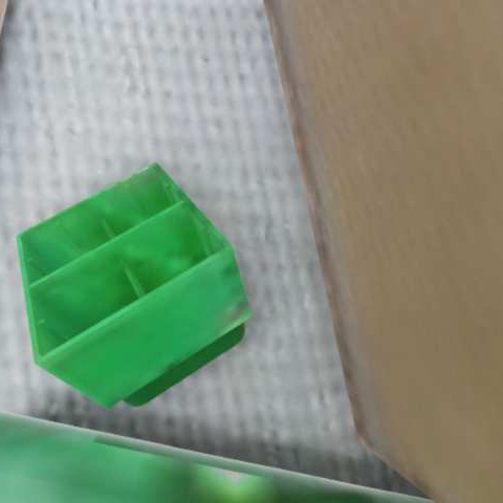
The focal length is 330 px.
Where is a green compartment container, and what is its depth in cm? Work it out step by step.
Location: (157, 302)
Edge pixels: (31, 345), (228, 241)
Span in pixels = √((228 − 31)² + (345 − 241)²) = 223 px
Actual span ≈ 6.2 cm
Distance from the camera = focal length × actual span ÷ span in pixels = 330 × 6.2 ÷ 223 = 9.2 cm
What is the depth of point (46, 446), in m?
0.101
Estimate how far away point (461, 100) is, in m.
0.080
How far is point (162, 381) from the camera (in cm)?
12.6
